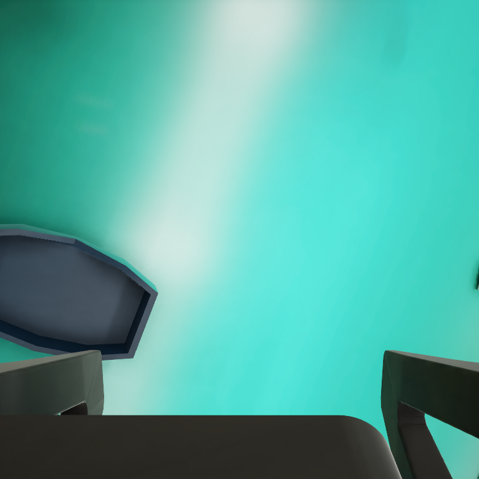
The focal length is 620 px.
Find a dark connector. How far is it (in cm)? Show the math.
Position in the image: (104, 310)
Edge pixels: (29, 349), (73, 235)
Span in pixels = √((73 − 29)² + (349 − 235)²) = 122 px
Physical span ≈ 3.2 cm
Distance from the camera = focal length × physical span ÷ span in pixels = 620 × 3.2 ÷ 122 = 16.3 cm
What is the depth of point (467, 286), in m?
0.217
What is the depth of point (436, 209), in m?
0.210
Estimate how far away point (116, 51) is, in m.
0.179
